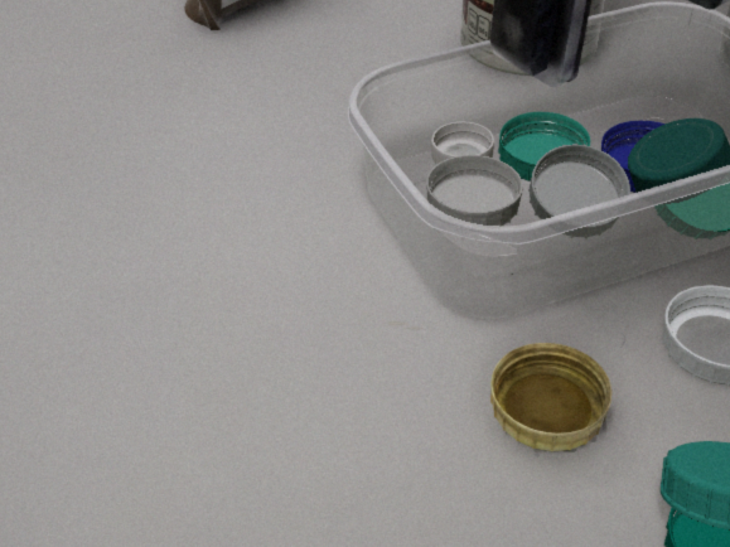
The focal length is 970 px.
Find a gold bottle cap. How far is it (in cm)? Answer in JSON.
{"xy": [574, 398], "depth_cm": 34.0}
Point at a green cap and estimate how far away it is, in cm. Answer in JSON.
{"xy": [705, 477], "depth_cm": 28.5}
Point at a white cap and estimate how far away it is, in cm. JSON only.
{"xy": [723, 347], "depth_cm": 35.6}
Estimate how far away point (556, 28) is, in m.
0.235
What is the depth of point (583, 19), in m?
0.233
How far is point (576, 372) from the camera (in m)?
0.347
